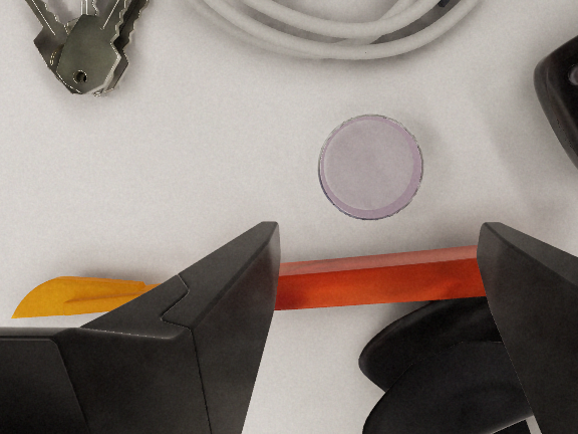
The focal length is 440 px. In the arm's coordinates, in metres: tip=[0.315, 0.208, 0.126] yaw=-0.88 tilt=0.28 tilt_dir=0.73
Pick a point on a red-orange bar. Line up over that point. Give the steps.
Red-orange bar: pixel (439, 282)
Spot straight below the gripper: (369, 213)
Offset right in the image ≈ 0.023 m
Offset up in the image ≈ -0.022 m
Image right, in the arm's axes = (cos(yaw), sin(yaw)) = (cos(-0.88), sin(-0.88)) = (0.637, -0.771)
Image up, in the arm's axes = (-sin(yaw), cos(yaw)) = (0.771, 0.637)
Move = offset right * image right + offset up * image up = 0.023 * (0.637, -0.771) + (-0.022) * (0.771, 0.637) = (-0.002, -0.032) m
New position = tip + move = (0.315, 0.208) + (-0.002, -0.032) = (0.313, 0.176) m
Distance to move = sqrt((-0.002)^2 + (-0.032)^2) = 0.032 m
Lined up before the move (within 0.02 m)? 0.032 >= 0.02, so no
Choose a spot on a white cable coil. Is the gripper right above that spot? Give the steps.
White cable coil: pixel (351, 31)
Spot straight below the gripper: (369, 213)
Offset right in the image ≈ -0.006 m
Offset up in the image ≈ 0.059 m
Image right, in the arm's axes = (cos(yaw), sin(yaw)) = (cos(-0.88), sin(-0.88)) = (0.637, -0.771)
Image up, in the arm's axes = (-sin(yaw), cos(yaw)) = (0.771, 0.637)
Move = offset right * image right + offset up * image up = -0.006 * (0.637, -0.771) + 0.059 * (0.771, 0.637) = (0.042, 0.042) m
New position = tip + move = (0.315, 0.208) + (0.042, 0.042) = (0.357, 0.250) m
Distance to move = sqrt(0.042^2 + 0.042^2) = 0.059 m
Lined up (within 0.02 m)? 0.059 >= 0.02, so no
